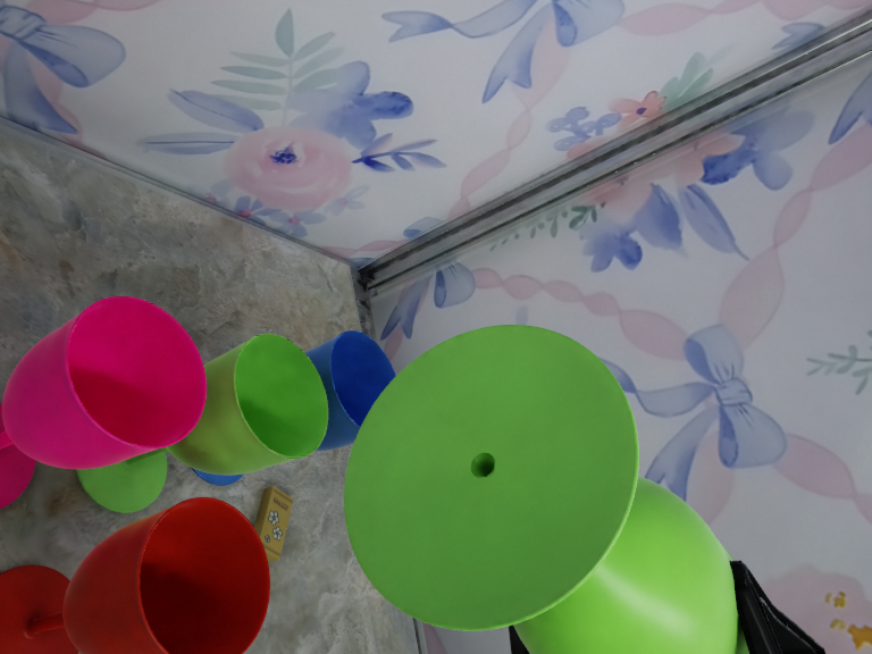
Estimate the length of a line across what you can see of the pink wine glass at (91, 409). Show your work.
Physical size ≈ 7.5 cm
Edges: (61, 326), (112, 464)
Size in the image = √((112 − 61)² + (464 − 326)²) = 147 px
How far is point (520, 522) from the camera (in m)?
0.160
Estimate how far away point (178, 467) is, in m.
0.573
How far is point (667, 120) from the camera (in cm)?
75.9
